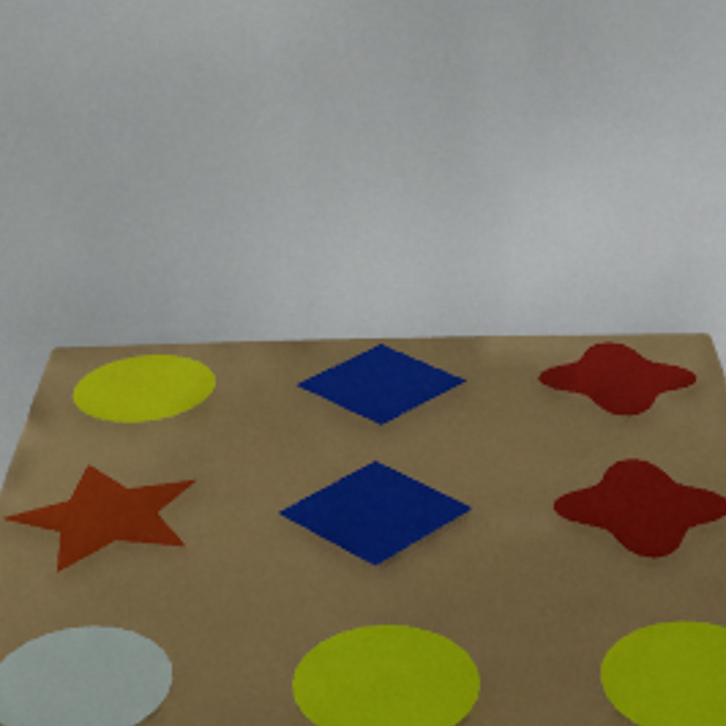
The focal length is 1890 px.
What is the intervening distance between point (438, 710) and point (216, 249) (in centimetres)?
8.9

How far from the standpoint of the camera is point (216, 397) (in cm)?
14.5

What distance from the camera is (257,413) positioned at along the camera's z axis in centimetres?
14.2

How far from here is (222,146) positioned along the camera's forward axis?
0.187 meters

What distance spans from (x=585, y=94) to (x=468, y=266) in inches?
0.85

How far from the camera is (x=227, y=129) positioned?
186mm

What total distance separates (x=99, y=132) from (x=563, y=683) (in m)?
0.092

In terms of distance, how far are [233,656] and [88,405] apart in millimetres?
34

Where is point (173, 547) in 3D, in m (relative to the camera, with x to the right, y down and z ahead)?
(-0.012, 0.012, 0.127)

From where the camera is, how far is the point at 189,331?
0.642 ft

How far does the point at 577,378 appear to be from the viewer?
0.145 meters

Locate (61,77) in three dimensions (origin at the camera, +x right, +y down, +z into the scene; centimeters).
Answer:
(-2.9, -2.8, 18.4)

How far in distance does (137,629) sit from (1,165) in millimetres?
81

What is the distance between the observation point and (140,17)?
181 millimetres

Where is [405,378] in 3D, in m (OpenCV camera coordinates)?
(0.003, 0.001, 0.146)

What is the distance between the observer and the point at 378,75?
18.3cm

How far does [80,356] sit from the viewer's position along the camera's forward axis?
152mm
